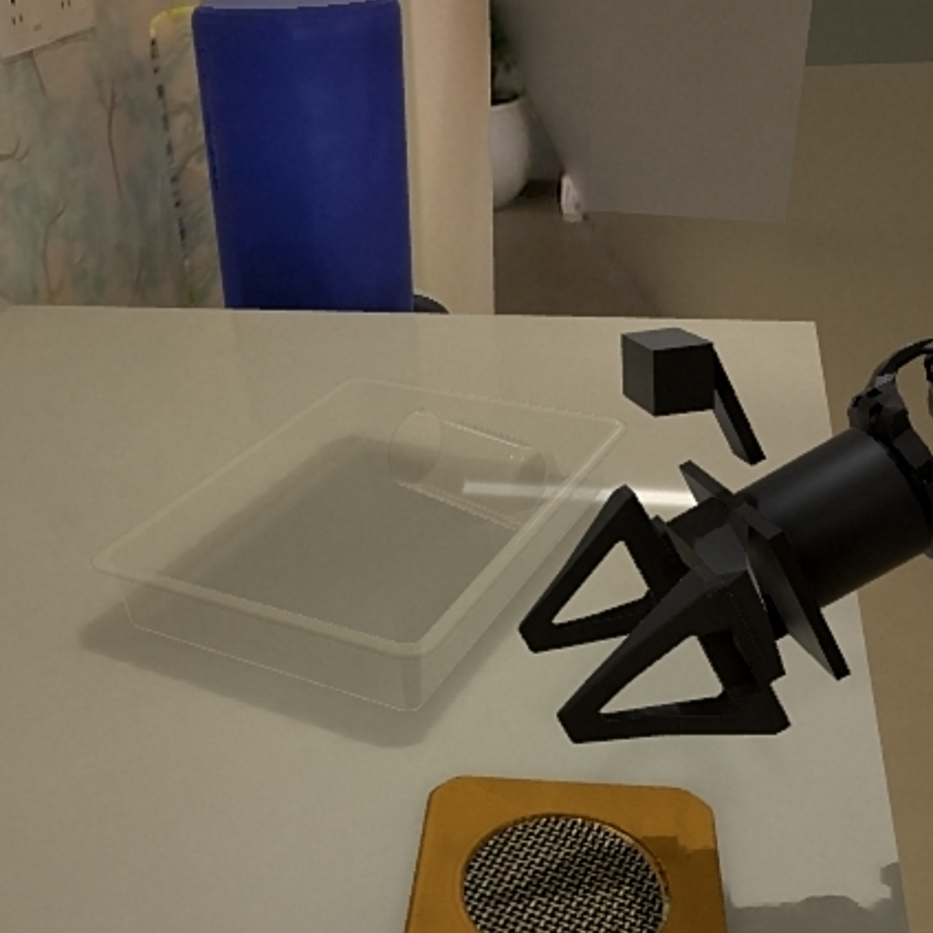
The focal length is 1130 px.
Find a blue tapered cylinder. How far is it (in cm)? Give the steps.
Location: (335, 196)
Endpoints: (207, 157), (406, 148)
Size in pixels = sqrt((406 - 207)^2 + (157 - 148)^2) = 199 px
Real size: about 25.6 cm
Depth = focal length * real size / size in pixels = 1130 * 25.6 / 199 = 145.4 cm
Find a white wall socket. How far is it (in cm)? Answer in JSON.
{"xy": [42, 12], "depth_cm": 133.8}
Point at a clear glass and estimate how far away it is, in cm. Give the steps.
Location: (425, 436)
Endpoints: (458, 508), (485, 427)
Size in pixels = sqrt((485 - 458)^2 + (508 - 427)^2) = 85 px
Real size: about 6.2 cm
Depth = focal length * real size / size in pixels = 1130 * 6.2 / 85 = 82.4 cm
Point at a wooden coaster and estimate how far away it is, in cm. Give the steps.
Location: (509, 854)
Endpoints: (411, 888), (725, 917)
Size in pixels = sqrt((725 - 411)^2 + (917 - 888)^2) = 315 px
Real size: about 14.5 cm
Depth = focal length * real size / size in pixels = 1130 * 14.5 / 315 = 52.0 cm
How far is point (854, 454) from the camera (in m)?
0.428
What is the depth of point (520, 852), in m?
0.560
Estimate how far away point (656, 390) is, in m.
0.403
